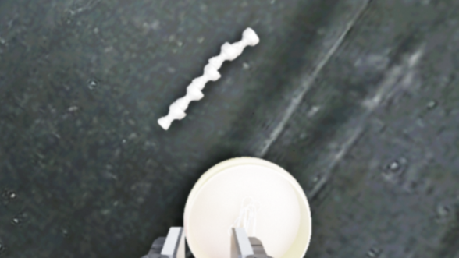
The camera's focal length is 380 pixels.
What's the move from fingertips to the knobbly rod seen at [249, 34], per gripper axis, in centimeters? No need to be exact. Tell me briefly.

Travel 2 centimetres right, 11 centimetres up and 5 centimetres forward.

Gripper aimed at point [101, 156], within 5 centimetres?

No

To aim at point [213, 132], where should the TCP go, across and up or down, in centimeters? No need to be exact. Tell me briefly.

The offset is 0 centimetres right and 5 centimetres up.

How far sideways must you move the gripper to be aligned with point [457, 19], in centimeters? No need to be exact. Tell me briefly.

Should be 16 centimetres right.

Along the approach direction, how far must the gripper still advance to reach point [457, 19], in centimeters? No need to be exact. Tell me briefly.

6 centimetres or so.

Determine the vertical component, in the gripper camera image, of point [457, 19]'s offset from the gripper's pointing line. (in centimeters) No need to be exact. Tell me briefly.

Looks like 12 centimetres up.

